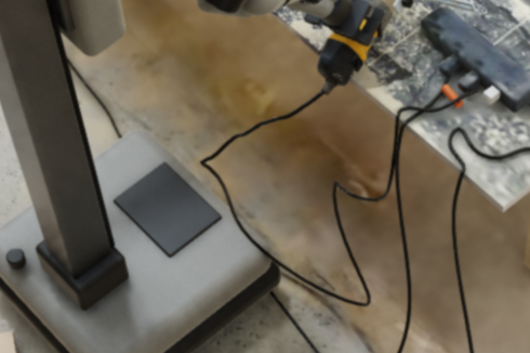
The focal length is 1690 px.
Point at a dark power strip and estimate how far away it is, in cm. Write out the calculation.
Location: (498, 66)
Opposite edges: (420, 20), (524, 106)
Size in the image = √((524 − 420)² + (106 − 20)²) = 135 px
Physical size ≈ 24.3 cm
Distance from the camera = focal length × physical size ÷ size in the image = 1690 × 24.3 ÷ 135 = 304.2 cm
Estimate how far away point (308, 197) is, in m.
3.908
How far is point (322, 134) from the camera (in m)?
3.999
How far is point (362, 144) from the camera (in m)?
3.973
